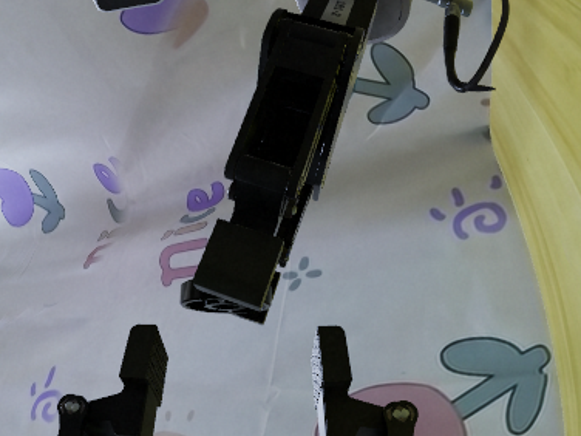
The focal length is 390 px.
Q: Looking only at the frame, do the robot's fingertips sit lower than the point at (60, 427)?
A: No.
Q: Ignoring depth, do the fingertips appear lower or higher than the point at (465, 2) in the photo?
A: The fingertips are lower in the photo.
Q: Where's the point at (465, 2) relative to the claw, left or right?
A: That's right.
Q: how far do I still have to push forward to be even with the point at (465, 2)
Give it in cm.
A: Looks like 14.2 centimetres.
